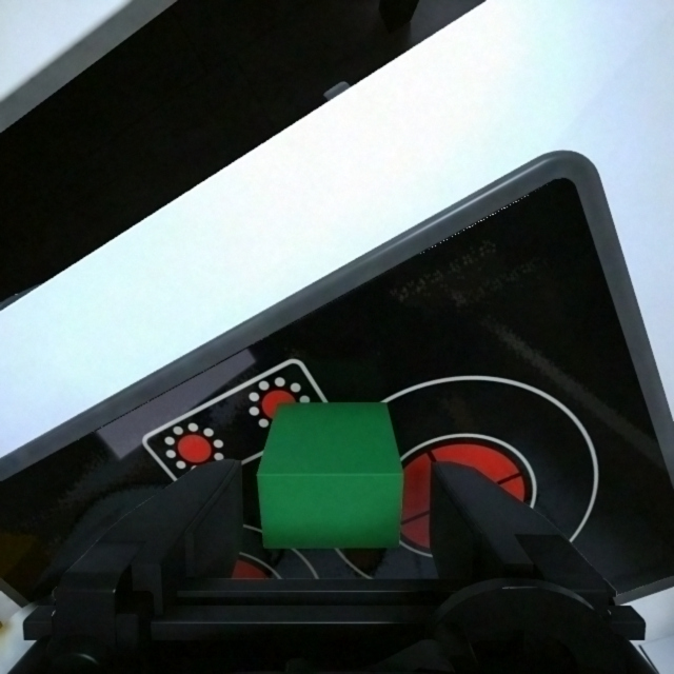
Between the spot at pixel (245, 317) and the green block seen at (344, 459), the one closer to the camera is the green block seen at (344, 459).
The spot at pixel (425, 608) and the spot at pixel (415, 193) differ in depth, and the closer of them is the spot at pixel (425, 608).
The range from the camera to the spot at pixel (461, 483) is 91 mm.
